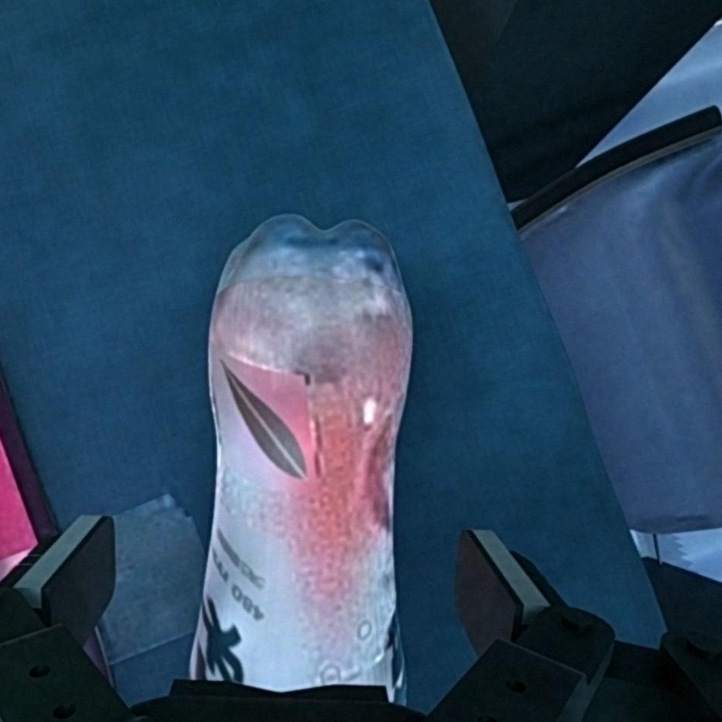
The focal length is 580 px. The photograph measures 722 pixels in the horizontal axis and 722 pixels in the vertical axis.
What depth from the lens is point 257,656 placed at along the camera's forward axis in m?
0.149

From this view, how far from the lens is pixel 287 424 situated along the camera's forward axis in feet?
0.524

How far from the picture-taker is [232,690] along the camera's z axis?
0.256 ft

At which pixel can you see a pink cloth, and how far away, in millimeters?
(11, 499), 205 millimeters

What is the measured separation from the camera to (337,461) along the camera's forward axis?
16.1 cm

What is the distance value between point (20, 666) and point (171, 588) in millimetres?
151

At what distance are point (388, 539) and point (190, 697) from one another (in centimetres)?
10.4

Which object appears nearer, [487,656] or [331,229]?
[487,656]

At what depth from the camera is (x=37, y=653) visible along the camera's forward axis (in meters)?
0.071

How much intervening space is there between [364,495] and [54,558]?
3.30 inches

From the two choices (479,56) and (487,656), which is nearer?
(487,656)

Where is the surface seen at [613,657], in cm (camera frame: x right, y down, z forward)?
(4.3, 5.1, 10.0)

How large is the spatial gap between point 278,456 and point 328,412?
1.9 centimetres

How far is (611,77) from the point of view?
40.1 centimetres

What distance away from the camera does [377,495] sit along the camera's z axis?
16.9 centimetres

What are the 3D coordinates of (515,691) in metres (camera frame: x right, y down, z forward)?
(0.020, 0.044, 0.076)

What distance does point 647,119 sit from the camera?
638 millimetres

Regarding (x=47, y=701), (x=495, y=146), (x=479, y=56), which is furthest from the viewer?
(x=495, y=146)
